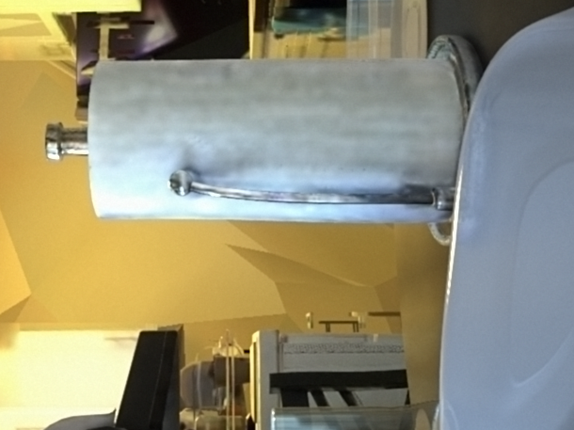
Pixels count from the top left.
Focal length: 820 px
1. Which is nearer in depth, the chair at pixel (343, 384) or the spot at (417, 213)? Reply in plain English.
Of the chair at pixel (343, 384) and the spot at (417, 213), the shallower in depth is the spot at (417, 213).
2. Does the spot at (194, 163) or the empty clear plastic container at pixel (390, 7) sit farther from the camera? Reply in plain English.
In this photo, of the spot at (194, 163) and the empty clear plastic container at pixel (390, 7), the more distant one is the empty clear plastic container at pixel (390, 7).
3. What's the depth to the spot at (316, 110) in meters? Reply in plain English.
The distance between the camera and the spot at (316, 110) comes out to 0.612 m.
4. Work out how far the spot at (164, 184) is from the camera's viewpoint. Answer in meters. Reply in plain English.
Relative to the camera, the spot at (164, 184) sits at a depth of 0.619 m.
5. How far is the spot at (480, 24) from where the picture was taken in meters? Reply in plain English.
From the lens, the spot at (480, 24) is about 0.601 m away.
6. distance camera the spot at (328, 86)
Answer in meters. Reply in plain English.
The range from the camera to the spot at (328, 86) is 0.620 m.
